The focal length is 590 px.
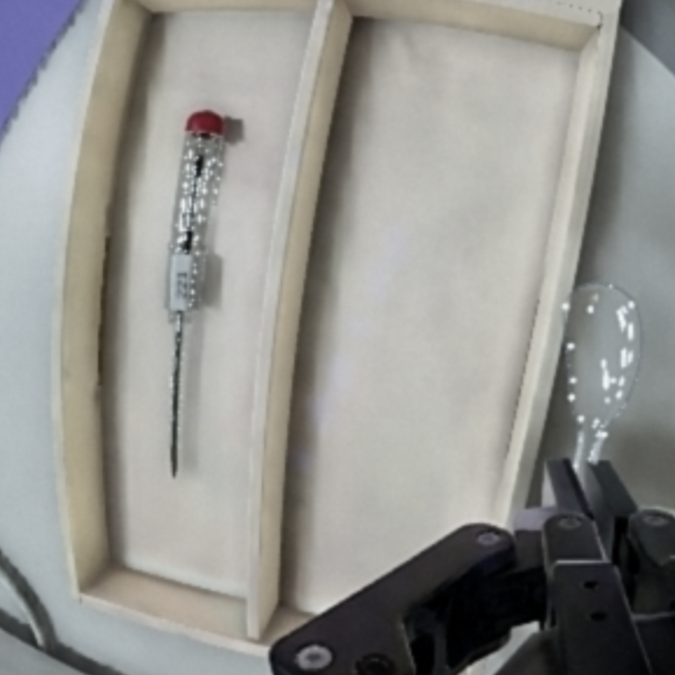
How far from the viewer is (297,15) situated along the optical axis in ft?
0.663

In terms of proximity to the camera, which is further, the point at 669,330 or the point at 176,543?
the point at 176,543

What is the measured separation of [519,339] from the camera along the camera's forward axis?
204 mm

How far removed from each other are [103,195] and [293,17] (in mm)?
99

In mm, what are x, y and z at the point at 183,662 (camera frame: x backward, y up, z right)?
(-261, -160, -85)

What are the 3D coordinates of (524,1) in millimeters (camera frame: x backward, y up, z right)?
(-162, 110, 55)

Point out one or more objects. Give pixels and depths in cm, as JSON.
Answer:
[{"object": "screwdriver", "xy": [192, 206], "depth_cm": 20.5}, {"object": "clear plastic spoon", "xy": [615, 372], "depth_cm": 14.6}]

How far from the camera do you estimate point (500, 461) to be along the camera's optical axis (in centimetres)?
21.3

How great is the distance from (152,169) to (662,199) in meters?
0.195

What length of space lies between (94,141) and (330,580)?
0.654 feet

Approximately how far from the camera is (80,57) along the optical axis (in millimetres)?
223

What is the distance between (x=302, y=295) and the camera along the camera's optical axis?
0.217 m

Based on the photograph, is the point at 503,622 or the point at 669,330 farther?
the point at 669,330

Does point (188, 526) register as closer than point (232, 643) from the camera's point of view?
No

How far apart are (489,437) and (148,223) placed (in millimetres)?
157

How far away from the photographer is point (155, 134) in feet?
0.719

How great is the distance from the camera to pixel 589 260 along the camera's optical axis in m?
0.197

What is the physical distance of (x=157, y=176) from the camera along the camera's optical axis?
22.2 cm
